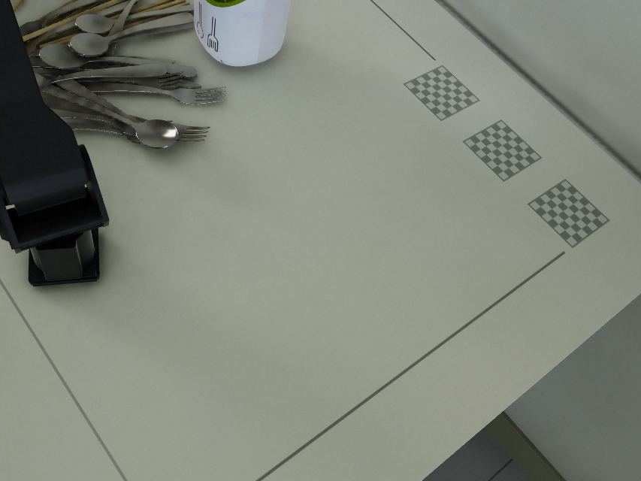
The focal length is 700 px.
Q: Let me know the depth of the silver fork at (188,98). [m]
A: 0.845
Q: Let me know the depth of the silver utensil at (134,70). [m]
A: 0.835
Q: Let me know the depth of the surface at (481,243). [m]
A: 0.802
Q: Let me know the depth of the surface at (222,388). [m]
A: 0.660
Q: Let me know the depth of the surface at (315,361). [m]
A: 0.691
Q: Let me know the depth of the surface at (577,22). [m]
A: 0.876
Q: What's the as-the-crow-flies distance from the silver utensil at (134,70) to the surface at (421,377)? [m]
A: 0.484
